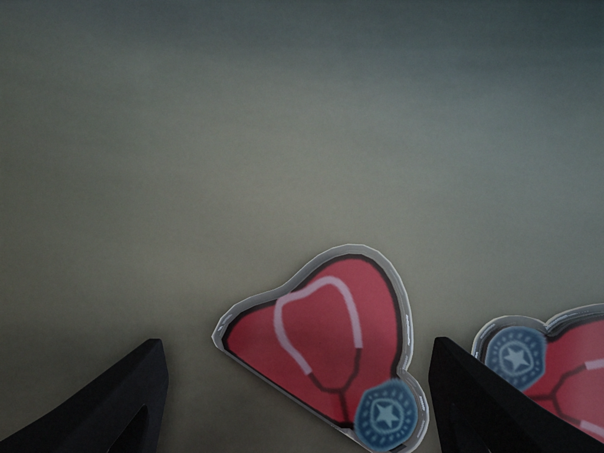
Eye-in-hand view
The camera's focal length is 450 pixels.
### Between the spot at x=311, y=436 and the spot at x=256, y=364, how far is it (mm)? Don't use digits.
Twenty-four millimetres

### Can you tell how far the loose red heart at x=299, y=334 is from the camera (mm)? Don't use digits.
One hundred twenty millimetres

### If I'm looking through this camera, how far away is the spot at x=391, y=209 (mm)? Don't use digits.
One hundred twenty-eight millimetres

